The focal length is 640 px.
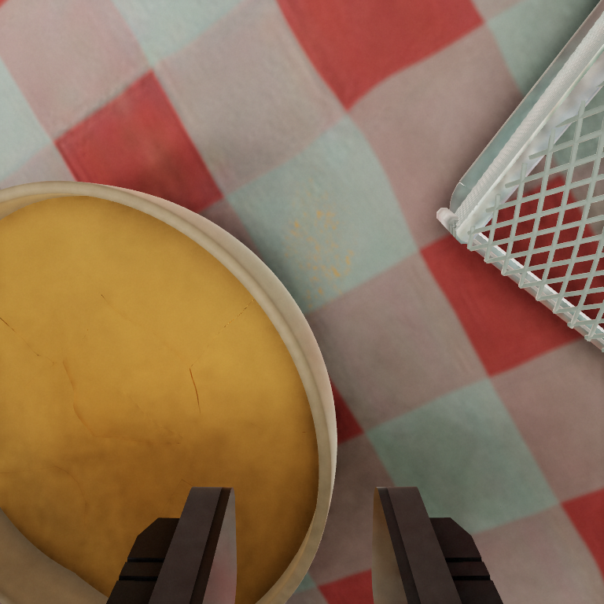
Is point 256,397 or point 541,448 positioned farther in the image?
point 541,448

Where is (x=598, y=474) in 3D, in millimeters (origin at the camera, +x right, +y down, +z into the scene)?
(81, 47, 174)

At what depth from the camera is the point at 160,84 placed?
0.183m

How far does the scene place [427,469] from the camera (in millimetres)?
187

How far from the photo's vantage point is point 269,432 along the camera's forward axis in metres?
0.147

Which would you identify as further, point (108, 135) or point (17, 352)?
point (108, 135)

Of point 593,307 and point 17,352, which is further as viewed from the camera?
point 17,352

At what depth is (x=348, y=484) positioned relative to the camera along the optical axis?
195 millimetres

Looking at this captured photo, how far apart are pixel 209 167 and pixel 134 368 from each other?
2.56 inches

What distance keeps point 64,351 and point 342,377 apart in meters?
0.078

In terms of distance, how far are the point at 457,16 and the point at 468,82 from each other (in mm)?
16

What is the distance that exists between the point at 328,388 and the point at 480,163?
0.229 feet

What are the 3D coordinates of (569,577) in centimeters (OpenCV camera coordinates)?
(7.7, 7.9, 18.3)

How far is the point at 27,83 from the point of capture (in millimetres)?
194

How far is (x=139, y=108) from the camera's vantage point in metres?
0.186

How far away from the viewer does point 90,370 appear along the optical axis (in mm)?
155

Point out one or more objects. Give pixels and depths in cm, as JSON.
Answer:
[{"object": "cream-white bowl", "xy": [295, 329], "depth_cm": 13.0}, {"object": "white wire mesh basket", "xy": [485, 181], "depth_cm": 14.3}]

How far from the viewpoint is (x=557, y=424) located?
0.570ft
